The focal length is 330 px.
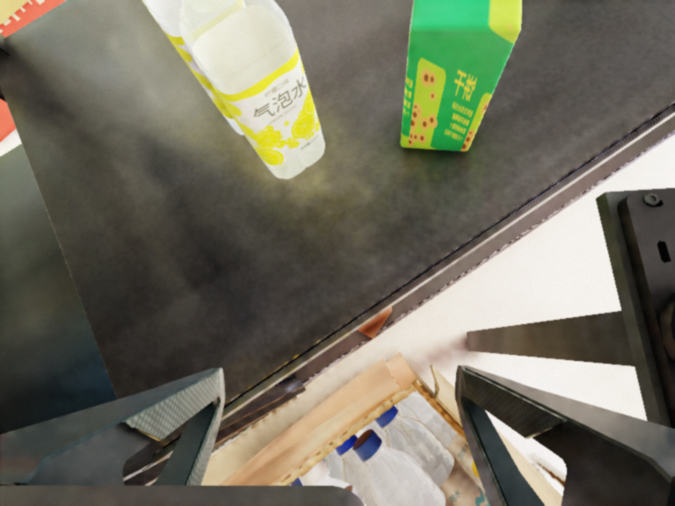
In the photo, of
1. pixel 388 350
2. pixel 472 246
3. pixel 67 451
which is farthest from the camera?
pixel 388 350

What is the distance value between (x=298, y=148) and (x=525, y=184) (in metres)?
0.177

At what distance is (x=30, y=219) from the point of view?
439 mm

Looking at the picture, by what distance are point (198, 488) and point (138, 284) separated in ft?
0.901

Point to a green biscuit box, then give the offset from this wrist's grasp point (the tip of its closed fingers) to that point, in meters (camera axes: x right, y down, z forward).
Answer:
[448, 78], offset (0.065, -0.157, 0.073)

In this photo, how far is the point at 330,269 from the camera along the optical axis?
0.853 feet

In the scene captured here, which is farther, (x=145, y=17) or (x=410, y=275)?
(x=145, y=17)

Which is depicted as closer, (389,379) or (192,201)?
(192,201)

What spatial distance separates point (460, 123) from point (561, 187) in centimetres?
9.5

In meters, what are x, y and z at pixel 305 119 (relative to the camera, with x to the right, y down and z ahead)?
(-0.022, -0.093, 0.231)

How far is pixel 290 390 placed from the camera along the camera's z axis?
59.6 centimetres

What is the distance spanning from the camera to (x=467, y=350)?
2.432 ft

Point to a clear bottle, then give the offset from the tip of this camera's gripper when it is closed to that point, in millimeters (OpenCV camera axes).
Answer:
(391, 472), offset (55, 177, 218)

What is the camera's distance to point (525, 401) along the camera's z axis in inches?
3.20

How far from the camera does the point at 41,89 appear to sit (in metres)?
0.355

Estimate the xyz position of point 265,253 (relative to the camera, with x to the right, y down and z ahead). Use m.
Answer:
(-0.058, 0.000, 0.271)

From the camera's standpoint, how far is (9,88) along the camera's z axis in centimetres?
36.2

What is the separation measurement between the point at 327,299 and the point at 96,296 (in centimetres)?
19.8

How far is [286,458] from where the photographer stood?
34.2cm
